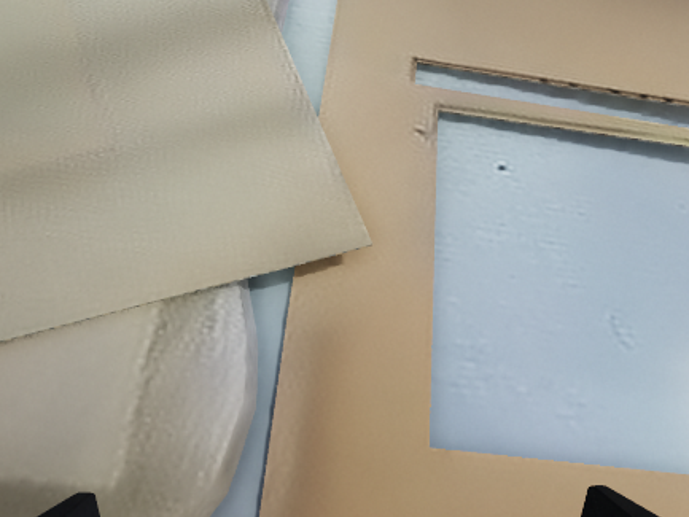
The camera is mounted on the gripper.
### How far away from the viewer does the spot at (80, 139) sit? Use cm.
28.3cm

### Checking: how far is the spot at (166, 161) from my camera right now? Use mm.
283mm

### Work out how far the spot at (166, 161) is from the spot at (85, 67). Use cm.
6.8cm

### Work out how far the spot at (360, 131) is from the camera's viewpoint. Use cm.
33.1cm

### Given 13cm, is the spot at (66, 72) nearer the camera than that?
No

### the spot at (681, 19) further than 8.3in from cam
Yes

